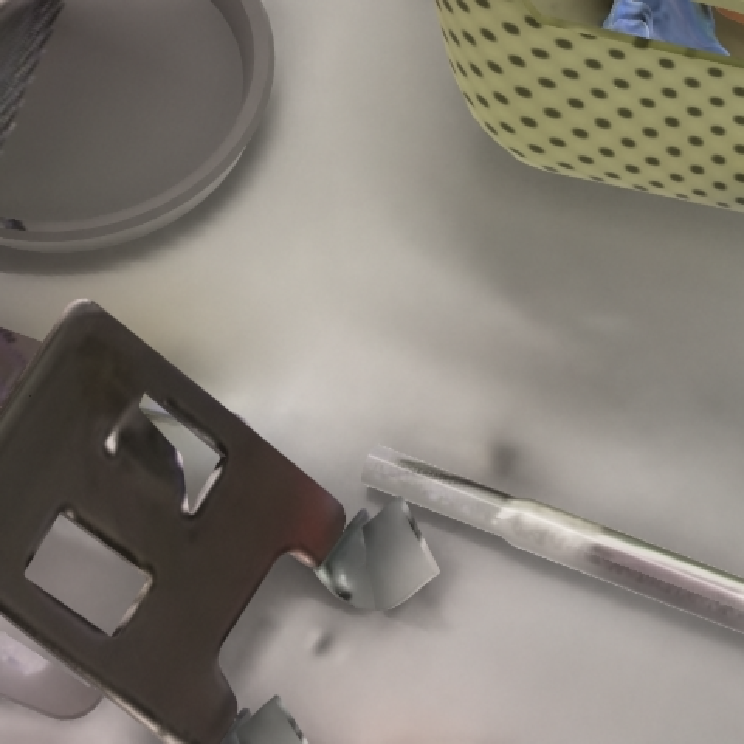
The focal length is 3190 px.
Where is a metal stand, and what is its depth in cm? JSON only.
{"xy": [89, 427], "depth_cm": 55.1}
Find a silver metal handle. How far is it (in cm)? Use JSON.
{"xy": [600, 546], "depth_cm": 58.6}
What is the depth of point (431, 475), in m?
0.595
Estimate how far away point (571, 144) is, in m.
0.607
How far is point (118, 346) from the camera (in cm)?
55.7
